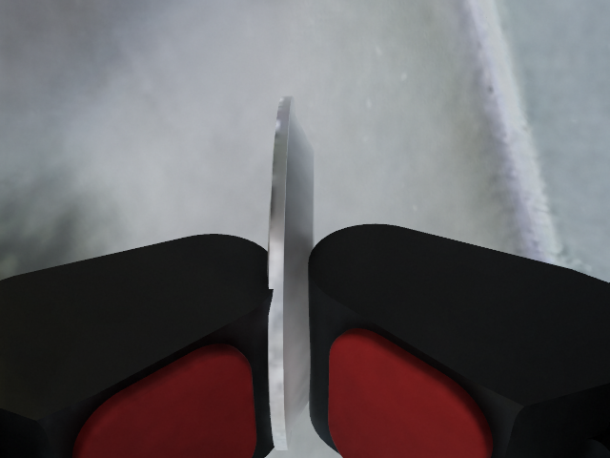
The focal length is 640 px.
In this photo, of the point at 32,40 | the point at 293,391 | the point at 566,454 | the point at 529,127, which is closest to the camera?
the point at 566,454

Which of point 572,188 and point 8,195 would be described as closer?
point 8,195

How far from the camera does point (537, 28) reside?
0.882 feet

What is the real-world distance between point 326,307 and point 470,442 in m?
0.031

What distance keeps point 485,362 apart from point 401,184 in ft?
0.652

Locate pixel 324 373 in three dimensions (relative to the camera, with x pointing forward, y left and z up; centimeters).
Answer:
(11.5, -0.4, -2.6)

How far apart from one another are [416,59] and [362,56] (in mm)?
31

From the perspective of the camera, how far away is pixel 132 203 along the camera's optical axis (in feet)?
0.703

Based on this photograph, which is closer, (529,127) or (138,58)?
(138,58)

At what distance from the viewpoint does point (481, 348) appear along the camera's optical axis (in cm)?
9.4

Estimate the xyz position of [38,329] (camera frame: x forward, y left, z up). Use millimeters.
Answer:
(98, 41, -15)

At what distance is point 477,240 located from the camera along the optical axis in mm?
323

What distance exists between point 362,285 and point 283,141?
0.030m

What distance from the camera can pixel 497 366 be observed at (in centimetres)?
9.1

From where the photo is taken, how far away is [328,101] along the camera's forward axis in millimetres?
255

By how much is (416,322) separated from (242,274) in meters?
0.030

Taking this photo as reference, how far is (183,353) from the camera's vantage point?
0.095 metres

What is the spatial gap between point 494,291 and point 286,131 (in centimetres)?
4.6

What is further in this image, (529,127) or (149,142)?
(529,127)

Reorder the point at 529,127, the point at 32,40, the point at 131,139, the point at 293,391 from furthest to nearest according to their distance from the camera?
the point at 529,127, the point at 131,139, the point at 32,40, the point at 293,391

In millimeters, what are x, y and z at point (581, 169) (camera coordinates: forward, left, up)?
(296, -128, 28)

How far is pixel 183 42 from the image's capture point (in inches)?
8.50

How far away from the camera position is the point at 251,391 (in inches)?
4.19
